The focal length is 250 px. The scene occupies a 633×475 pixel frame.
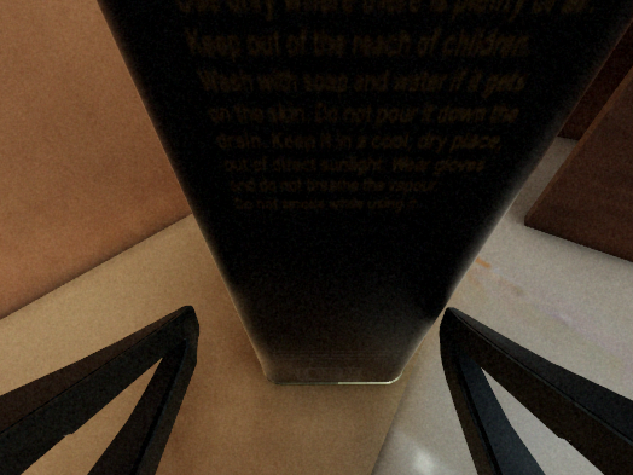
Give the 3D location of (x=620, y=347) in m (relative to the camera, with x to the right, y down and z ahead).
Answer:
(0.202, 0.073, 0.158)

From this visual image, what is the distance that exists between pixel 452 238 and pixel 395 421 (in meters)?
0.122

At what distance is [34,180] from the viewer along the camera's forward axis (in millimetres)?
167

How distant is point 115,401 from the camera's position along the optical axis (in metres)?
0.136

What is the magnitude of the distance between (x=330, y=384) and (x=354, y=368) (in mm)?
26

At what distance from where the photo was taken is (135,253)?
0.219 metres

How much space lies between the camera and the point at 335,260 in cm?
6.7

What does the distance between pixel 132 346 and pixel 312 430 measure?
10.3cm

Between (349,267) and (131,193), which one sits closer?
(349,267)

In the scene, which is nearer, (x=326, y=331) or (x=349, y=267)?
(x=349, y=267)

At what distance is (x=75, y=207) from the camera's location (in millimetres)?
189

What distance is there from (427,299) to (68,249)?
257mm

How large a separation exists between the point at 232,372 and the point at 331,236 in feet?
0.423

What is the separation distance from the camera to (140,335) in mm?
72

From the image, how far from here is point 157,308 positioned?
0.585ft

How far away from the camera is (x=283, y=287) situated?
0.076 meters

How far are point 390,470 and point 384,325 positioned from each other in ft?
0.278

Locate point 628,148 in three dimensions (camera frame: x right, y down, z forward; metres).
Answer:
(0.230, -0.065, 0.178)

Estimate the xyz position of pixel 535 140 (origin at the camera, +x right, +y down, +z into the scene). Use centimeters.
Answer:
(4.0, -1.8, 4.5)

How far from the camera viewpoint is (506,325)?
0.170 m

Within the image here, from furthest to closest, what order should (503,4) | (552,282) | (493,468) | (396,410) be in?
(552,282) > (396,410) > (493,468) > (503,4)

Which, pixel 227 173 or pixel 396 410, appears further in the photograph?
pixel 396 410

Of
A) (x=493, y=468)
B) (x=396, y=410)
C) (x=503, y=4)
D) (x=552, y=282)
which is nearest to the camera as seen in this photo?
(x=503, y=4)
